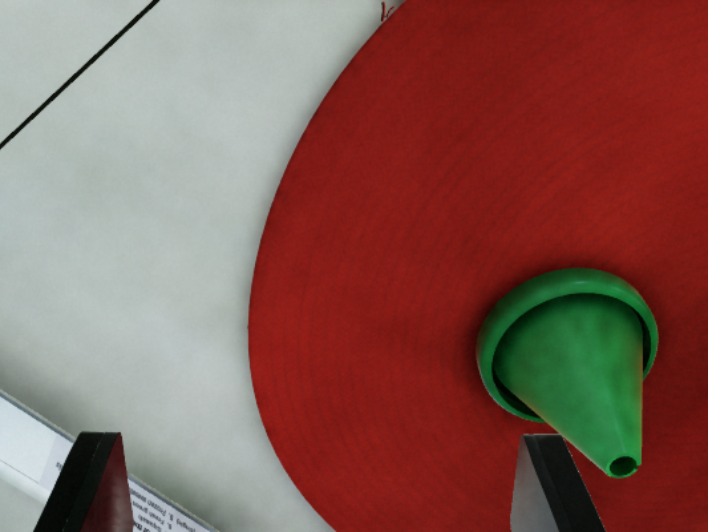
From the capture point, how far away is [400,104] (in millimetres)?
266

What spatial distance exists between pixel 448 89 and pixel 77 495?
18.9 cm

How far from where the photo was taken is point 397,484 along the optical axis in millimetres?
357

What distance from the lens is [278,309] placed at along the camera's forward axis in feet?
1.000

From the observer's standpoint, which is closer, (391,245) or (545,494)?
(545,494)

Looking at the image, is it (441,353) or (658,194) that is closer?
(658,194)

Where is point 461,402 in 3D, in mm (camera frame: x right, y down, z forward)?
(45, 57, 335)

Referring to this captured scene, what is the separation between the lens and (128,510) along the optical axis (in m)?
0.135

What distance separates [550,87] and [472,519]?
0.677 ft

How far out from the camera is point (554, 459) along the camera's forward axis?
0.411 feet

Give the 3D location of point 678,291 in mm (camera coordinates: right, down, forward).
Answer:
(126, 10, 313)

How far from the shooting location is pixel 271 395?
32.6cm

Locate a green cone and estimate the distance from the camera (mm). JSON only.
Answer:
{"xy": [559, 339], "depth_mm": 291}

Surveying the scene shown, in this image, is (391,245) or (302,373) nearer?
(391,245)

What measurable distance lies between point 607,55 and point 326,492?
21.7 cm

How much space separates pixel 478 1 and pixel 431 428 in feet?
0.582

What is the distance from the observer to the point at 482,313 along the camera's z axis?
0.312 meters

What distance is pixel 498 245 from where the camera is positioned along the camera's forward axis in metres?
0.297
